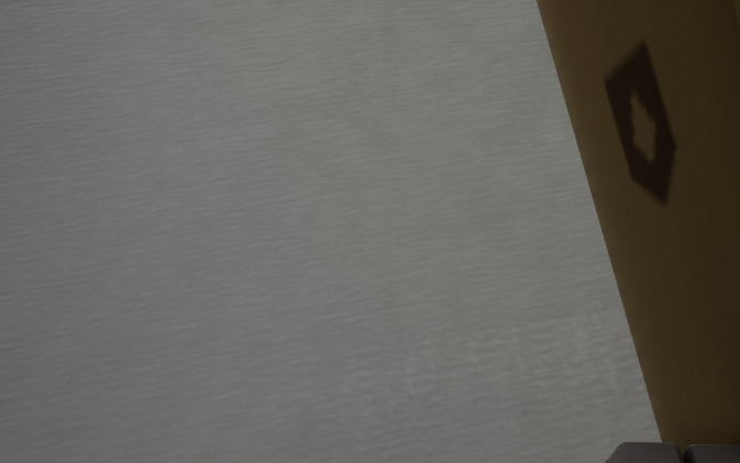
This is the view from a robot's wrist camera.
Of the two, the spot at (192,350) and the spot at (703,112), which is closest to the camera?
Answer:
It looks like the spot at (703,112) is nearer.
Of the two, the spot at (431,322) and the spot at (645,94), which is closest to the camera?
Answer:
It looks like the spot at (645,94) is nearer.
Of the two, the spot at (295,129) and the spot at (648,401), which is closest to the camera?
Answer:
It looks like the spot at (648,401) is nearer.
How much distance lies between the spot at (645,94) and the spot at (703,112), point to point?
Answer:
About 0.008 meters.
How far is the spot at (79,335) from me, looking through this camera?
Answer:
Somewhere near 0.261 meters.
